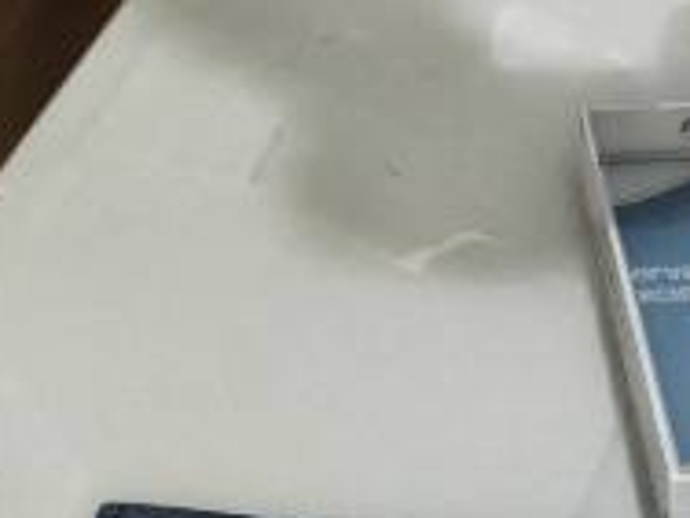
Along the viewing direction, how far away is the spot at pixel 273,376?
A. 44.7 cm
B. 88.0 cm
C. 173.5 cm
A

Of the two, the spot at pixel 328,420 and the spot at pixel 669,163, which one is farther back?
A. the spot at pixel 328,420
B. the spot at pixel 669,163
B

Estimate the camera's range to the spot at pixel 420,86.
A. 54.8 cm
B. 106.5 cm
A

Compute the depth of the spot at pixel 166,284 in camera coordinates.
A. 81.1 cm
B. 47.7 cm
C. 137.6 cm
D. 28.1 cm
B

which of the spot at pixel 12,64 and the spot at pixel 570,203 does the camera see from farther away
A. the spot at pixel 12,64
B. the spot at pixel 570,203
A

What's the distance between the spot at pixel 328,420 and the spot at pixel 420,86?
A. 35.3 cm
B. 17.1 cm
B

